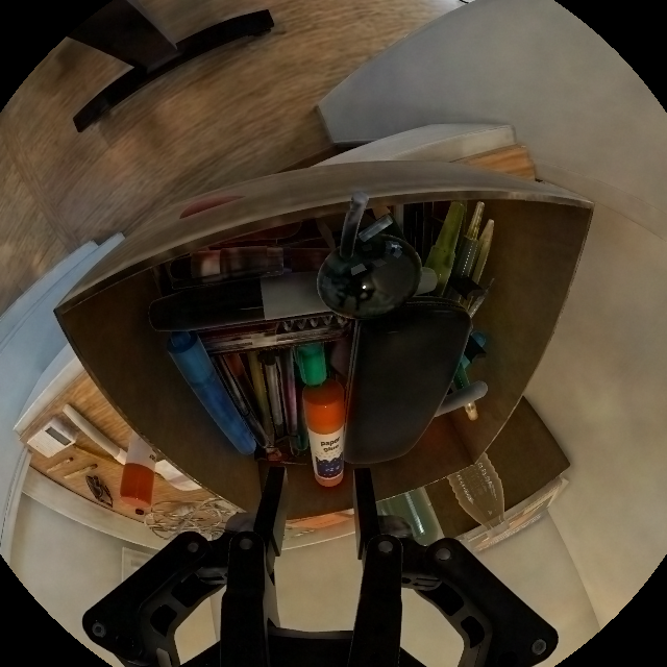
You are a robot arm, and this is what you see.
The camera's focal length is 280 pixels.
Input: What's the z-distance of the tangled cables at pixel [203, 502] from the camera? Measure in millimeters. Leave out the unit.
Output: 338
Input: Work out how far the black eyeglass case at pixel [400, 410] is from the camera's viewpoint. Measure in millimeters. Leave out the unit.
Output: 154
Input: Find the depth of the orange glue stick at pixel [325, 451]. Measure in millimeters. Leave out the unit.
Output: 182
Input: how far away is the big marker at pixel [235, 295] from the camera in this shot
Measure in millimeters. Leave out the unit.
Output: 101
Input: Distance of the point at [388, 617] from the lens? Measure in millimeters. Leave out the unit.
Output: 42
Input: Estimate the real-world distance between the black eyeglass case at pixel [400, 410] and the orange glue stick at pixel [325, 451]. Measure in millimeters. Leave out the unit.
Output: 66
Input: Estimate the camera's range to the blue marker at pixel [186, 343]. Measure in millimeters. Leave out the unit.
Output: 108
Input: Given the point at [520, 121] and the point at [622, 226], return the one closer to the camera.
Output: point at [622, 226]
